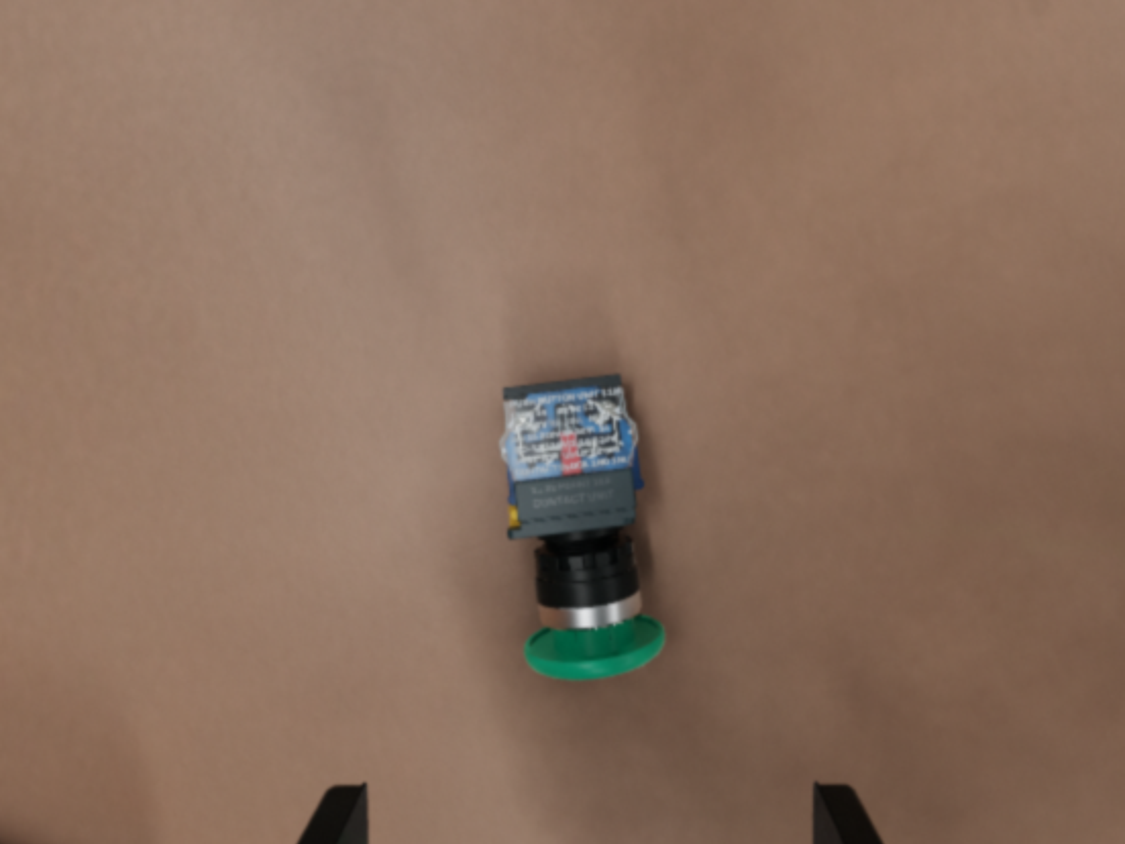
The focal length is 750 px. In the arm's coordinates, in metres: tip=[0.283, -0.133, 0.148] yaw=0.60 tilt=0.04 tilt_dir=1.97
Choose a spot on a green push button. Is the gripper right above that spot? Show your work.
Green push button: pixel (585, 447)
Where the gripper would land: (590, 664)
Gap right in the picture ~ -0.002 m
Gap up in the picture ~ 0.054 m
Picture right, in the arm's axes = (cos(yaw), sin(yaw)) = (cos(0.60), sin(0.60)) = (0.825, 0.565)
Picture up, in the arm's axes = (-sin(yaw), cos(yaw)) = (-0.565, 0.825)
Move = gap right * picture right + gap up * picture up = -0.002 * (0.825, 0.565) + 0.054 * (-0.565, 0.825) = (-0.032, 0.043) m
Target = tip + move = (0.283, -0.133) + (-0.032, 0.043) = (0.251, -0.090) m
Distance to move = sqrt((-0.032)**2 + 0.043**2) = 0.054 m
Lined up (within 0.02 m)? 0.054 >= 0.02, so no
